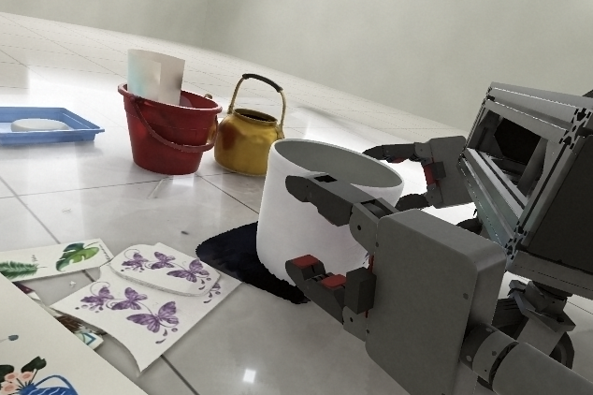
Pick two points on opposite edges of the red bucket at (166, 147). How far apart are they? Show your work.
Real span: about 21.9 cm
Edge pixels: (128, 126), (216, 137)
Span in pixels = sqrt((216 - 128)^2 + (137 - 126)^2) = 89 px
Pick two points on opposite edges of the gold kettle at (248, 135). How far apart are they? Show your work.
Real span: about 27.3 cm
Edge pixels: (231, 170), (275, 82)
Span in pixels = sqrt((275 - 231)^2 + (170 - 82)^2) = 98 px
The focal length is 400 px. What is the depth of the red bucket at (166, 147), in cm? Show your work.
Depth = focal length * real span / span in pixels = 400 * 21.9 / 89 = 98.4 cm
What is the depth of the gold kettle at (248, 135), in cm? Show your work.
Depth = focal length * real span / span in pixels = 400 * 27.3 / 98 = 111.4 cm
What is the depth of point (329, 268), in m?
0.663
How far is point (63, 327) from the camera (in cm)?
48.8
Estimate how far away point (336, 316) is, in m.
0.502
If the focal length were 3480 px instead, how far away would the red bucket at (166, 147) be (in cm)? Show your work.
Depth = focal length * real span / span in pixels = 3480 * 21.9 / 89 = 856.3 cm
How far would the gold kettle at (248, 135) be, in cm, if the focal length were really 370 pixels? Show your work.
Depth = focal length * real span / span in pixels = 370 * 27.3 / 98 = 103.1 cm
